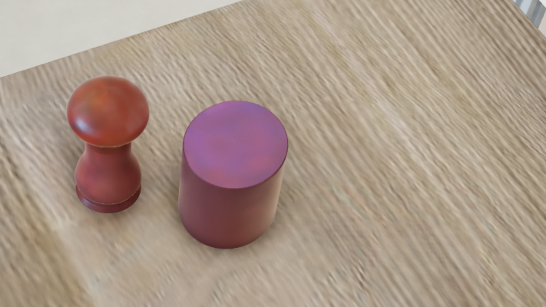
- How far away from the viewer does the red knob-headed peg located at (98, 120) sit in millimetres? Leave out the unit.
= 398
- Quick one: the surface at (523, 269) or the surface at (411, 20), which is farther out from the camera?
= surface at (411, 20)
- Tell me the distance from the camera to the purple-topped cylinder located at (227, 169). [millimetres] Leave out the unit.
= 409
- So how far away from us is the surface at (342, 166) in this picture in millimetres? Leave out the unit.
= 465
